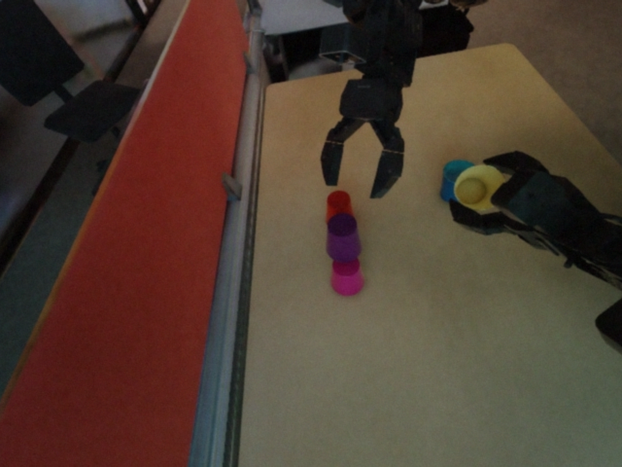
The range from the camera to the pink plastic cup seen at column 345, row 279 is 560 mm.
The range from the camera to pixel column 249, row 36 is 1226 mm.
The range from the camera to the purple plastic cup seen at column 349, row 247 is 531 mm.
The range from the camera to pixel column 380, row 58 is 371 mm.
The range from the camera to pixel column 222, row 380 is 515 mm.
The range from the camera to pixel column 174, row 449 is 404 mm.
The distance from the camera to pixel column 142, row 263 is 381 mm.
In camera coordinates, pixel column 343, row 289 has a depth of 594 mm.
